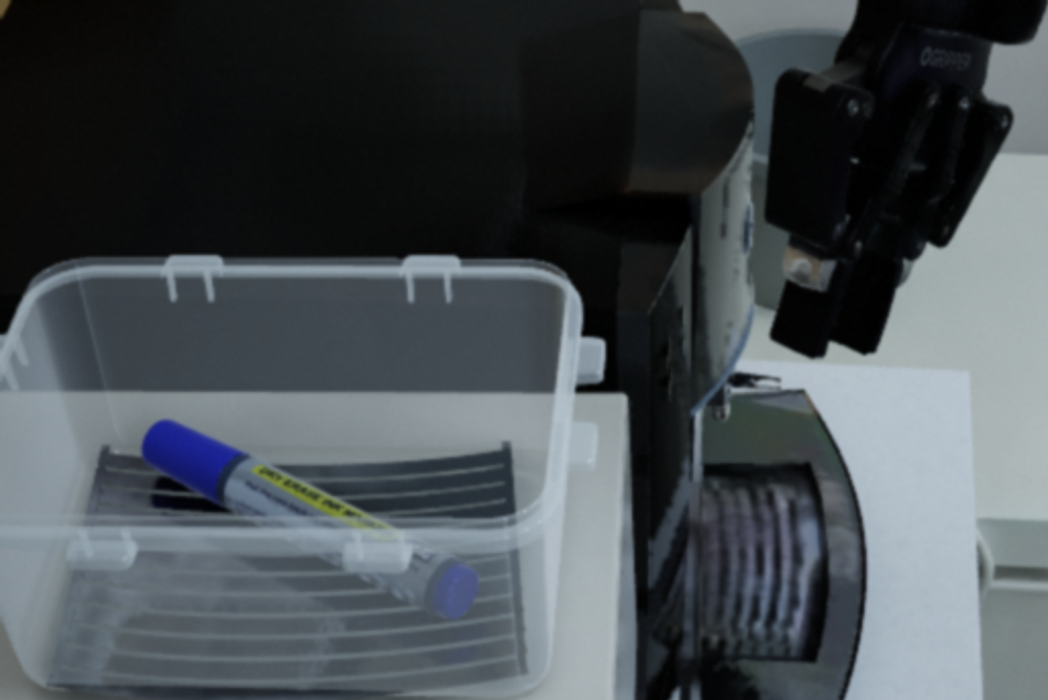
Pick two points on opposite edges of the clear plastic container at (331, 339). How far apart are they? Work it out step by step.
Actual size ≈ 13.5 cm
Edge pixels: (296, 689), (304, 259)
Size in pixels = sqrt((304 - 296)^2 + (689 - 259)^2) = 430 px
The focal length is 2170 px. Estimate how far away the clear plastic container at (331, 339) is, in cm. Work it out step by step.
Distance = focal length * actual size / size in pixels = 2170 * 13.5 / 430 = 68.1 cm
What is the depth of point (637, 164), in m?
0.938
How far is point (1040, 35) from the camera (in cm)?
170.1
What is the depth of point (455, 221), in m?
0.932
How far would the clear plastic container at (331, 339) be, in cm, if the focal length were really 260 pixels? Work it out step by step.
Distance = focal length * actual size / size in pixels = 260 * 13.5 / 430 = 8.2 cm
